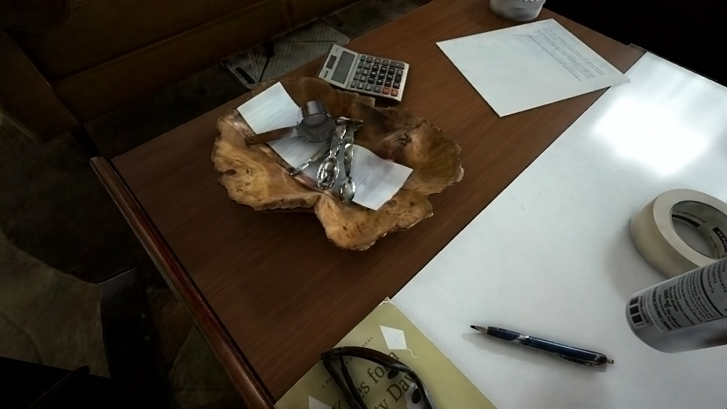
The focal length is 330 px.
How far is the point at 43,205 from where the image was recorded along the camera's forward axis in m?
0.885

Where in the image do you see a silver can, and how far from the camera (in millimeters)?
[698,300], 250 millimeters

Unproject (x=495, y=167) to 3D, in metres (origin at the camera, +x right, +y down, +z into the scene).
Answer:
(0.188, -0.053, 0.475)

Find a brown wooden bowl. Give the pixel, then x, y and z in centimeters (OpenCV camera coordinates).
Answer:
[238,166], at (-15.0, -4.6, 39.9)

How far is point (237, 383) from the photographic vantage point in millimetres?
306

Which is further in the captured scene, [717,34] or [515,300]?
[717,34]

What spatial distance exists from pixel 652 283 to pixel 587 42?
1.653 feet

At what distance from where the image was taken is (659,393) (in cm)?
32.5

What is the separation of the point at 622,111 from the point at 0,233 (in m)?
1.387

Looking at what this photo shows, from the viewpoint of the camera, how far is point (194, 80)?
1.182 metres

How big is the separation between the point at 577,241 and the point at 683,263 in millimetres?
101

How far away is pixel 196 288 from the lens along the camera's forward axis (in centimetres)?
38.4

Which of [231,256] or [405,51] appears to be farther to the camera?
[405,51]

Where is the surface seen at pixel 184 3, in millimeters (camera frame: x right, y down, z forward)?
(-435, -488, 808)

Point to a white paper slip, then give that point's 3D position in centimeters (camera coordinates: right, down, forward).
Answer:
[362, 166], at (-0.1, -5.0, 43.8)

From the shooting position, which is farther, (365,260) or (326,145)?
(326,145)

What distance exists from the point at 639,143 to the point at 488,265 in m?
0.341

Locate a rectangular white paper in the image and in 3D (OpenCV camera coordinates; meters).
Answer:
[511, 78], at (0.260, -0.221, 0.584)

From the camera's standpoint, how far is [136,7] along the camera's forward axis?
0.748 meters

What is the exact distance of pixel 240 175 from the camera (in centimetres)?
39.3

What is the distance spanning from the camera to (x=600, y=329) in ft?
1.171
